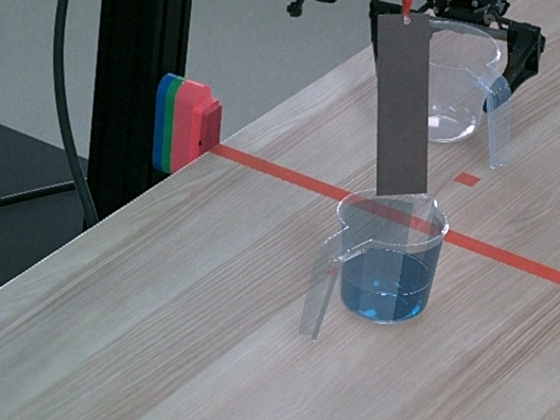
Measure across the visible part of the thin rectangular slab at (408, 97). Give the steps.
True size ≈ 4.3 cm
Opposite edges: (377, 97), (428, 98)
Apparent size = √((428 - 377)² + (98 - 97)²) = 51 px
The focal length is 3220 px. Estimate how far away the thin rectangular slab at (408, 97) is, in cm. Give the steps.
Depth = focal length · true size / apparent size = 3220 · 4.3 / 51 = 271.5 cm
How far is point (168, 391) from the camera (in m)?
2.555
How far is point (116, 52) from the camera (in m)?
2.905
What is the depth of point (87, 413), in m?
2.516
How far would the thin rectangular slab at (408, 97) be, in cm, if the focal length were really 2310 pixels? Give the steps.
Depth = focal length · true size / apparent size = 2310 · 4.3 / 51 = 194.8 cm
